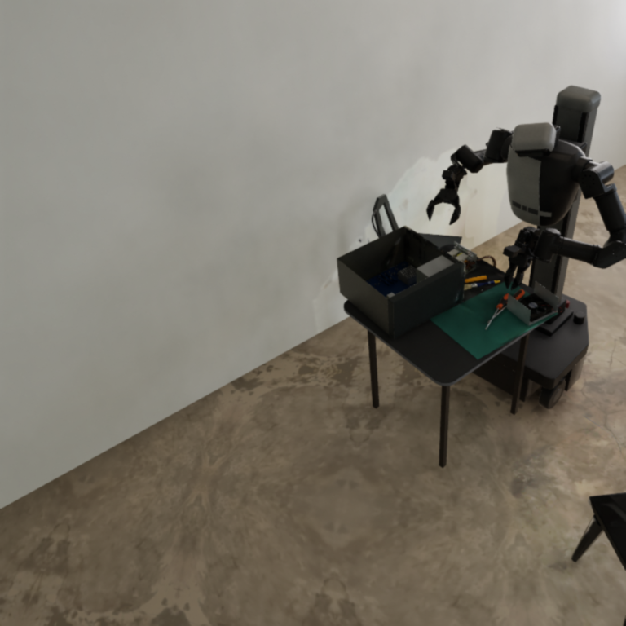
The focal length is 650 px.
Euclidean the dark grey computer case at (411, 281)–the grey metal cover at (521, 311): 0.53 m
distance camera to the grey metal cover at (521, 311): 2.78 m
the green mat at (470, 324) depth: 2.82 m
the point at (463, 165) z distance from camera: 2.98 m
